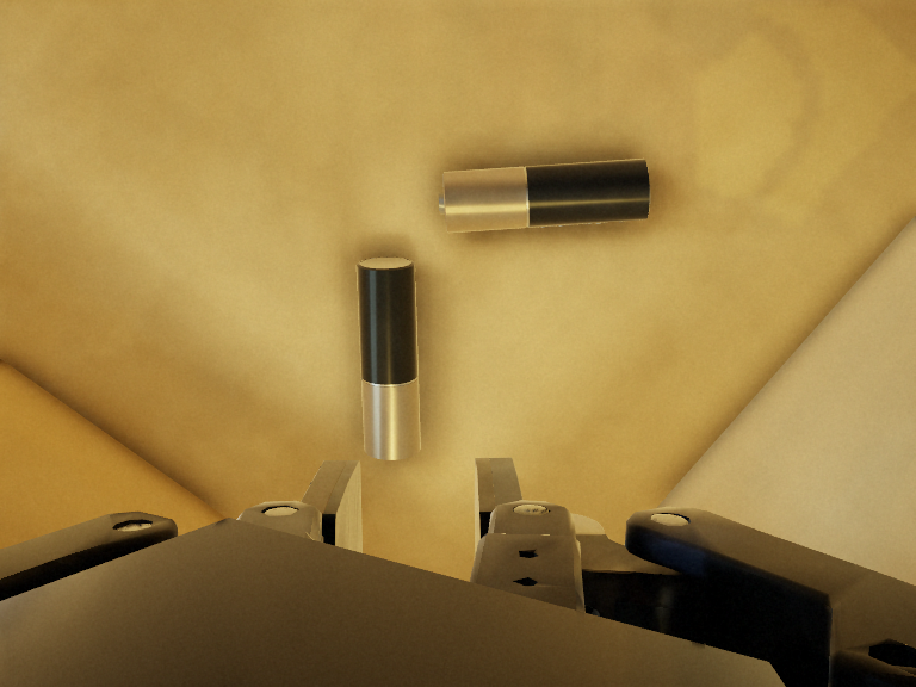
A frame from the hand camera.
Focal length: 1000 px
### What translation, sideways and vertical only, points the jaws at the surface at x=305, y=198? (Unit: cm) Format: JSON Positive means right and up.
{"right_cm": -3.0, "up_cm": 6.0}

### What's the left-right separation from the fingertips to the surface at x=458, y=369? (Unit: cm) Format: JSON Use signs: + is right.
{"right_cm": 0.8}

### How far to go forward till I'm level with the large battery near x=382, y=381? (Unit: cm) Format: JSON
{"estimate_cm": 5.9}

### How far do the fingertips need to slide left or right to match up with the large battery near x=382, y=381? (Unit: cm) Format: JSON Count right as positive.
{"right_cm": -1.1}

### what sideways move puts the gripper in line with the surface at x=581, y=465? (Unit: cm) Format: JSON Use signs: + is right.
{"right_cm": 4.0}

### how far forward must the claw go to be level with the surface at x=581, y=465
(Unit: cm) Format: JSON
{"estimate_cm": 7.6}

